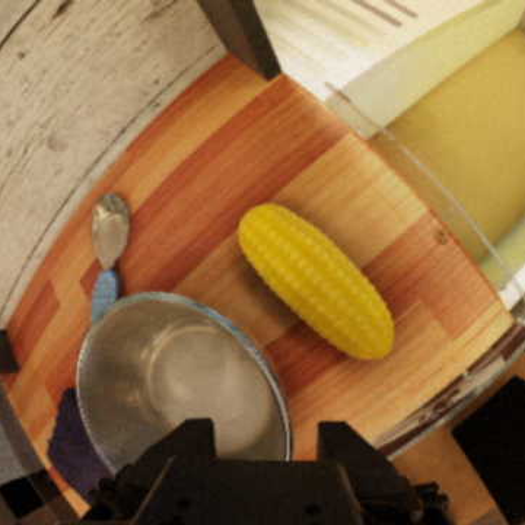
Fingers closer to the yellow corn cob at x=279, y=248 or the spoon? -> yellow corn cob
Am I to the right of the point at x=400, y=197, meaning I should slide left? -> No.
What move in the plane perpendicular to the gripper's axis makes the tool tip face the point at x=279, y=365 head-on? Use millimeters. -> 4 right / 20 up
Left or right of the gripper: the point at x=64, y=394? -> left
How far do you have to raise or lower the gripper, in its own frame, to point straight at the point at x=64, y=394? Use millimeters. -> 21 down
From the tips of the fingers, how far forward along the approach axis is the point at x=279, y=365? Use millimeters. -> 50
